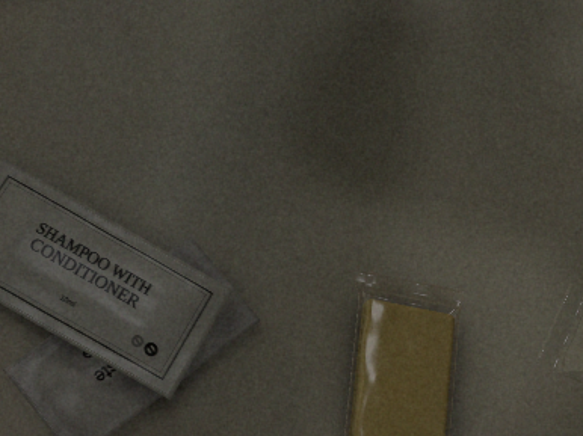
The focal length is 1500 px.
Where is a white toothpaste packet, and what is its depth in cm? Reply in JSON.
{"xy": [65, 397], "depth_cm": 50.5}
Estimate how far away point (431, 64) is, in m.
0.58
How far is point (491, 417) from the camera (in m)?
0.54
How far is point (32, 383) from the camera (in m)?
0.51
